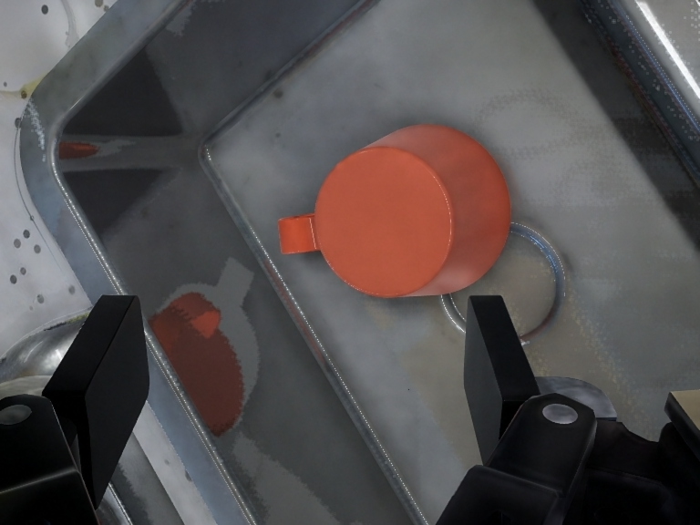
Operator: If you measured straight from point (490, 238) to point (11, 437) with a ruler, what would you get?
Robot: Estimated: 0.171 m.
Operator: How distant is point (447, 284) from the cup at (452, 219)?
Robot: That's roughly 0.030 m.
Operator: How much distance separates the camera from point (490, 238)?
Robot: That's 0.253 m.
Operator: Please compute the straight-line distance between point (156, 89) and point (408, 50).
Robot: Somewhere around 0.084 m.
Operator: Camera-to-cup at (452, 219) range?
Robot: The camera is 0.229 m from the cup at (452, 219).
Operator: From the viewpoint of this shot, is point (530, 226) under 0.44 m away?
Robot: Yes
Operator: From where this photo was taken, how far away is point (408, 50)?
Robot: 0.269 m.
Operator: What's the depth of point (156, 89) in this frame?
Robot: Around 0.256 m.
